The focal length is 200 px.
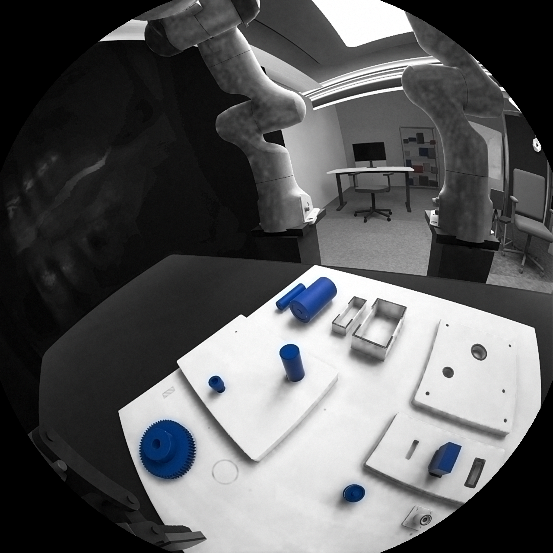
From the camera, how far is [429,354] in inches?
6.06

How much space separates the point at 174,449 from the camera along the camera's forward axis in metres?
0.12

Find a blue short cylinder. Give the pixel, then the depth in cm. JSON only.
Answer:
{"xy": [288, 351], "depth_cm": 15.2}

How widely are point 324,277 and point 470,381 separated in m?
0.21

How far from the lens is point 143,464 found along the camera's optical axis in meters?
0.10

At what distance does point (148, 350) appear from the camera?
260 millimetres

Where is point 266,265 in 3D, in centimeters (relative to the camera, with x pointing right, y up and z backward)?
(-2.0, 2.4, -41.8)

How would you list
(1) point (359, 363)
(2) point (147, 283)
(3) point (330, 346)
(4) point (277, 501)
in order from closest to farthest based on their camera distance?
(4) point (277, 501)
(1) point (359, 363)
(3) point (330, 346)
(2) point (147, 283)

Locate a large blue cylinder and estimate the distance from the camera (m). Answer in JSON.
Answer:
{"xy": [312, 296], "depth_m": 0.235}

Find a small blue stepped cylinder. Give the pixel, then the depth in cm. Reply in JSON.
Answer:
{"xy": [354, 489], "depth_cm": 7.2}

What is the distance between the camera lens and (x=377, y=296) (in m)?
0.25

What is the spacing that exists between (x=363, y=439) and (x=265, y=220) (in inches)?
21.09

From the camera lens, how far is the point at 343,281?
298 millimetres

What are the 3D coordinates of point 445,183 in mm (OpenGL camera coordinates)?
(376, 207, -308)

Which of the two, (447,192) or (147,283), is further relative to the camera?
(147,283)

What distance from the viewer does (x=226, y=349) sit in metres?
0.21

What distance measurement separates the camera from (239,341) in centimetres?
22.2

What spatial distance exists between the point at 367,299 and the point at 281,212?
353 mm

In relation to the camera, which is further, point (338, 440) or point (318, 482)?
point (338, 440)

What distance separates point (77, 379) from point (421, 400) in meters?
0.50
